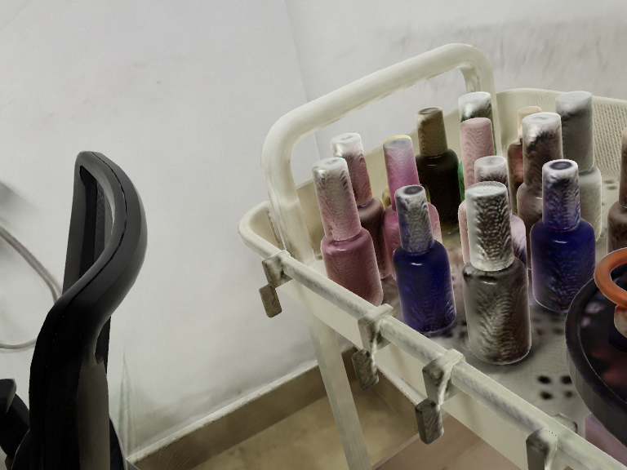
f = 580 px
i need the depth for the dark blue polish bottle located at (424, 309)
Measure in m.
0.271 metres
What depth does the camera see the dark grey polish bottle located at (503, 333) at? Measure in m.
0.241 metres
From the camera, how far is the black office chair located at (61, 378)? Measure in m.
0.289 metres
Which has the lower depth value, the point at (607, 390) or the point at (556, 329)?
the point at (607, 390)
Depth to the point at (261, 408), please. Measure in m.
1.369 metres
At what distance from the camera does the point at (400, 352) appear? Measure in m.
0.240 metres
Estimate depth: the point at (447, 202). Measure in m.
0.350 metres
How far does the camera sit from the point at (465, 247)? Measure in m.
0.311 metres
